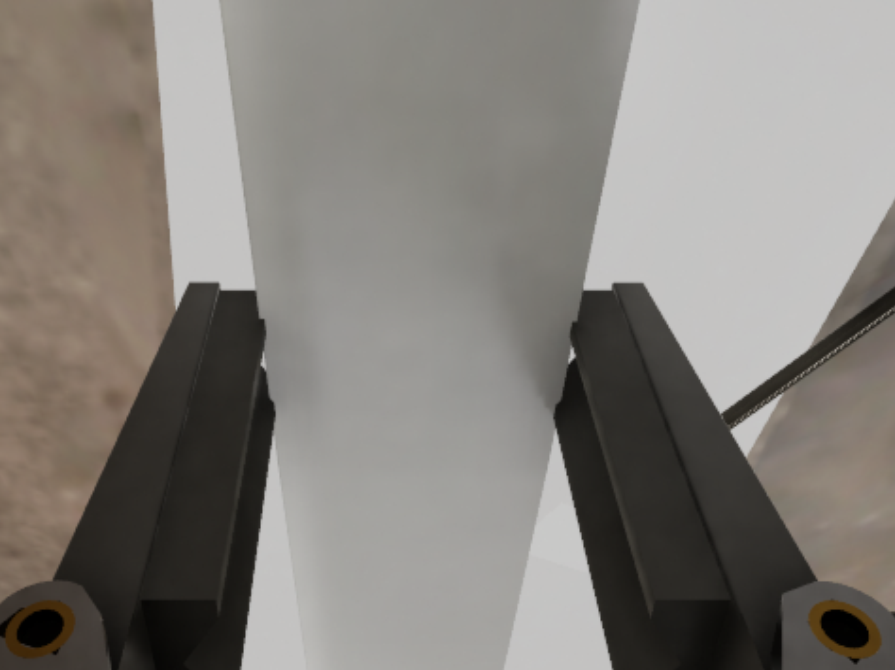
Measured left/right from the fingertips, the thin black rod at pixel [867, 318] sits 3.1 inches right.
